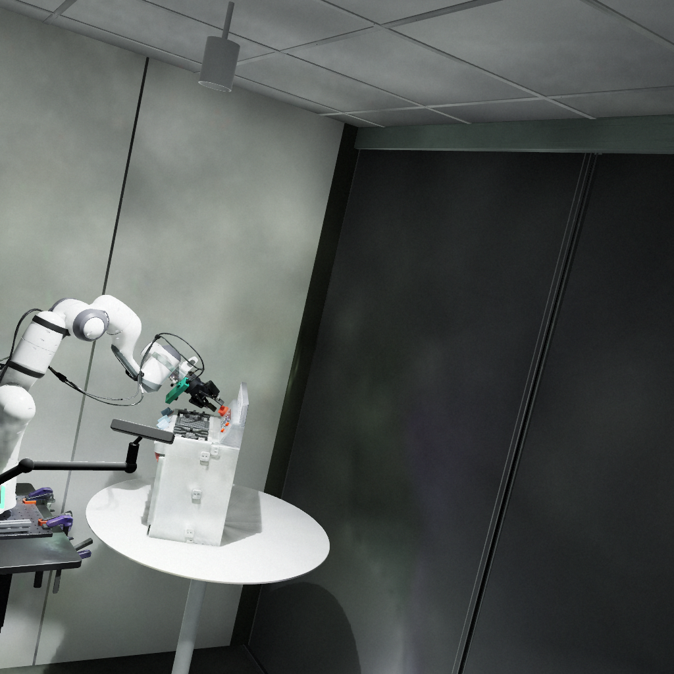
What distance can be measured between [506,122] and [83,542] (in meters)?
2.061

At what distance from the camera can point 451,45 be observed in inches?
75.52

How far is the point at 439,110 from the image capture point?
108.14 inches

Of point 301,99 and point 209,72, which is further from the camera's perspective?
point 301,99

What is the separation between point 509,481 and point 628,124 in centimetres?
134.3

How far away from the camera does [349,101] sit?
9.715 ft

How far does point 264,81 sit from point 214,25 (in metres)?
0.700

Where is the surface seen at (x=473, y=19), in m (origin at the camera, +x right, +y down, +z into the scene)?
(0.314, -0.731, 1.687)

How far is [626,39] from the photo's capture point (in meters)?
1.595

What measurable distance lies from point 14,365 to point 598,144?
1.931m

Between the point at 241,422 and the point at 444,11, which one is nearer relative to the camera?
the point at 444,11

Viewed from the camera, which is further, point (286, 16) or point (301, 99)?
point (301, 99)

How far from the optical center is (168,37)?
257.0 centimetres

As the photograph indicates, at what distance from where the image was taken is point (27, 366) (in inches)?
88.04

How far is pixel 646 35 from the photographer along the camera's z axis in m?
1.530

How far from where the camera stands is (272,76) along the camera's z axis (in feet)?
9.301

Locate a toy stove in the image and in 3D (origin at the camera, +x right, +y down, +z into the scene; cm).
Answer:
[207,475], at (-44.7, 47.6, 252.0)

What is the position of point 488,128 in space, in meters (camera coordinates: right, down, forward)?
(0.568, -0.780, 2.745)
